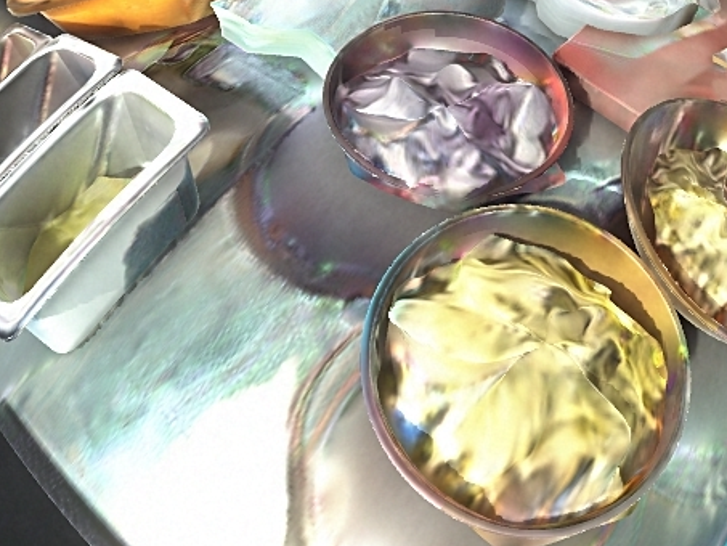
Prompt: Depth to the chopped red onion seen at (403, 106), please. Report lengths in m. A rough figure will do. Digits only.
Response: 0.31

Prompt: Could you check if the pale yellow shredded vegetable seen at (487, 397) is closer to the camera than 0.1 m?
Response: no

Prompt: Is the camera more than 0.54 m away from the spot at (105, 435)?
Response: no

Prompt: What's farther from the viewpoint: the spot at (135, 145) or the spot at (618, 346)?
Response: spot at (135, 145)

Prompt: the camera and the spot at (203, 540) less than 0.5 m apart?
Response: yes

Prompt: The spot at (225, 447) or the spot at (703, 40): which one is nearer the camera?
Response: spot at (225, 447)

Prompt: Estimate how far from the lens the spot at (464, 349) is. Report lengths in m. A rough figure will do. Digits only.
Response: 0.22

